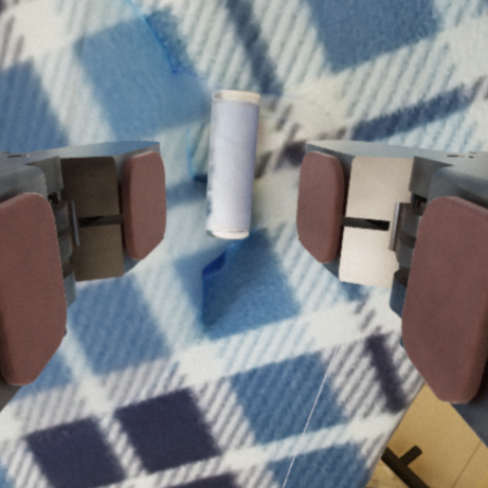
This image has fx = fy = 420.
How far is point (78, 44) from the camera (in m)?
0.194
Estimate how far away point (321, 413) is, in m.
0.231
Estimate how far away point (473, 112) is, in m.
0.191
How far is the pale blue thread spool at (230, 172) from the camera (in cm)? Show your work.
Real size ≈ 6.3 cm
Opposite edges: (226, 239), (236, 90)
Size in the image = √((236 - 226)² + (239 - 90)²) = 149 px
Distance = focal length × real size / size in the image = 420 × 6.3 / 149 = 17.8 cm
